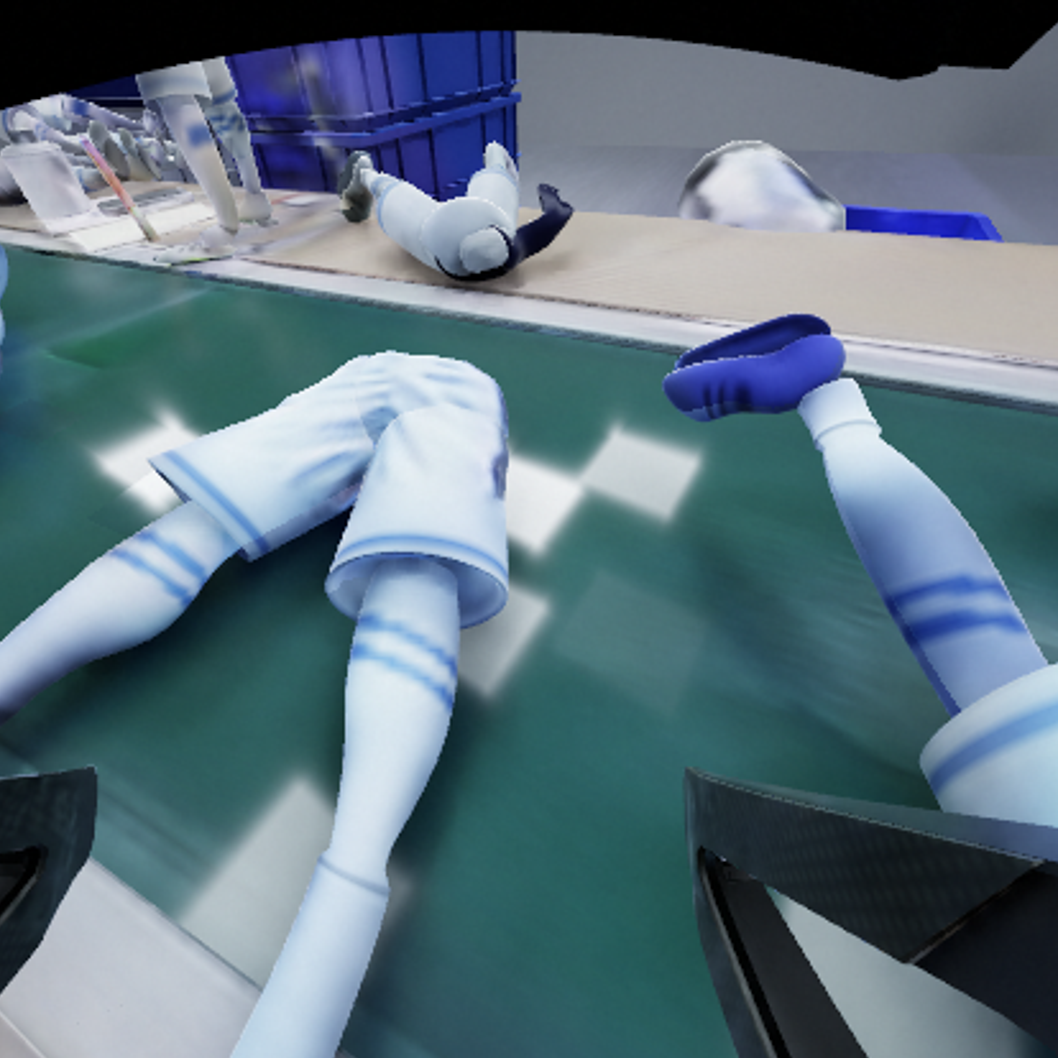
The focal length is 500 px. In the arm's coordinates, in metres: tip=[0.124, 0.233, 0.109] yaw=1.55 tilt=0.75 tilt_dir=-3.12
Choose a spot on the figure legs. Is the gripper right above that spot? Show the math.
Figure legs: at (392, 576)
Spot straight below the gripper: (454, 916)
Error right in the picture ≈ -0.025 m
Error up in the picture ≈ 0.093 m
Picture right, in the arm's axes = (cos(yaw), sin(yaw)) = (cos(1.55), sin(1.55)) = (0.021, 1.000)
Picture up, in the arm's axes = (-sin(yaw), cos(yaw)) = (-1.000, 0.021)
Move = error right × picture right + error up × picture up = -0.025 × (0.021, 1.000) + 0.093 × (-1.000, 0.021) = (-0.094, -0.023) m
Goal = tip + move = (0.124, 0.233) + (-0.094, -0.023) = (0.030, 0.210) m
Length of the move = √((-0.094)² + (-0.023)²) = 0.097 m
Lined up (within 0.02 m)? 0.097 ≥ 0.02, so no
